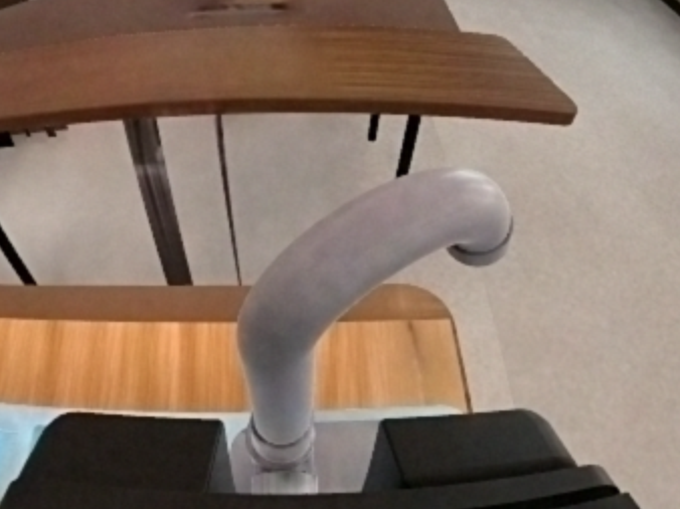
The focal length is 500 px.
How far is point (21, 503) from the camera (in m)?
0.03
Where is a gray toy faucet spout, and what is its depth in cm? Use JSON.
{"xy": [282, 369], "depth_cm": 11.2}
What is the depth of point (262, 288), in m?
0.10
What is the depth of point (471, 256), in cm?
13.6
